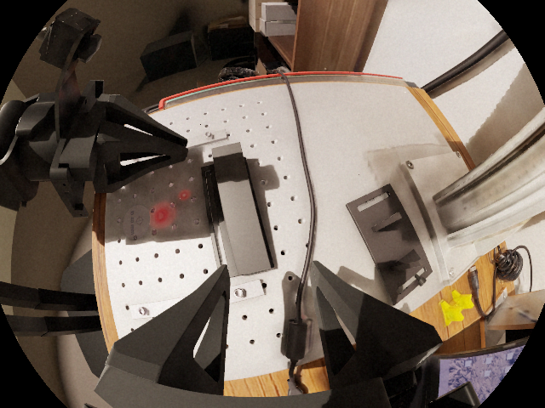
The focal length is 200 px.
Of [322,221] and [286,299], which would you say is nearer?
[286,299]

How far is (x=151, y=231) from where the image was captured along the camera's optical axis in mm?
183

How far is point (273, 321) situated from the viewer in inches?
6.26

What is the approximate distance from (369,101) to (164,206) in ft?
1.093

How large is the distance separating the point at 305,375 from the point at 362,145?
0.909 ft

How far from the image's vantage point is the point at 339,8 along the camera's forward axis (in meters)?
0.347

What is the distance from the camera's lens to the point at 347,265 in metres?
0.180

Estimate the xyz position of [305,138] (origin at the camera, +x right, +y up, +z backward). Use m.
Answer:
(0.040, 0.081, -0.233)

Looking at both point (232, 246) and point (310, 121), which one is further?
point (310, 121)

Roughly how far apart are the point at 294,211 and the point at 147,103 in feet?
6.180

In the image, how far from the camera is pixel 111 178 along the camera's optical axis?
0.411 feet

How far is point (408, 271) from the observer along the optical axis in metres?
0.173

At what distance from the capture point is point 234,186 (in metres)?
0.178

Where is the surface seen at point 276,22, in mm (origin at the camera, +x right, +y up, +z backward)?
(16, 764, -593)

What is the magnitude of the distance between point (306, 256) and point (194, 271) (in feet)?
0.349

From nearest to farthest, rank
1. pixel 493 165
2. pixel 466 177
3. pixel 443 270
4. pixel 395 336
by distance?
pixel 395 336, pixel 493 165, pixel 466 177, pixel 443 270

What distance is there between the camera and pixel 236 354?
14.5 cm
